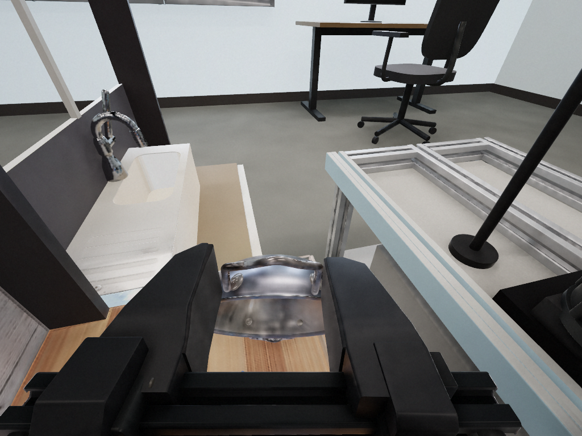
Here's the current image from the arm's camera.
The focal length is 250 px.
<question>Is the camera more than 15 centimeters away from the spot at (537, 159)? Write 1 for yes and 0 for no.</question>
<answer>1</answer>
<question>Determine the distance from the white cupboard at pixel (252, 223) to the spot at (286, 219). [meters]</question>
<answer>0.719</answer>
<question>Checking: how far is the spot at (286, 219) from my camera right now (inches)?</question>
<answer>46.7</answer>
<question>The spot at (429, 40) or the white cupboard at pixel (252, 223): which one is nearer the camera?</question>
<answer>white cupboard at pixel (252, 223)</answer>
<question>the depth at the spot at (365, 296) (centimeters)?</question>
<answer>6.7</answer>
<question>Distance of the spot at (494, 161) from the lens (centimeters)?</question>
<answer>59.0</answer>
